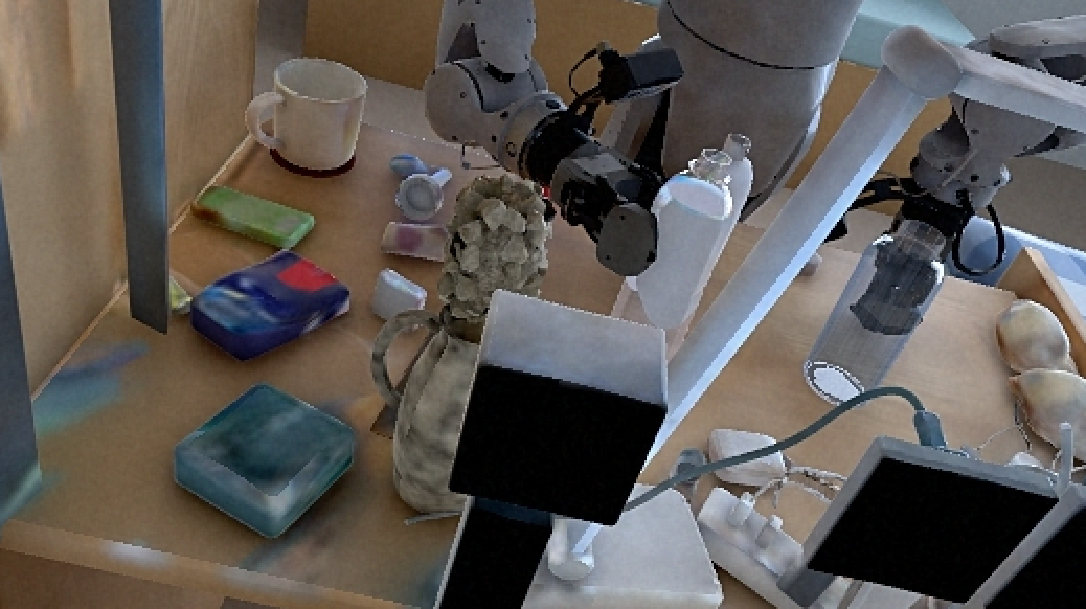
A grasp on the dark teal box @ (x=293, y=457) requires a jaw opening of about 9 centimeters.
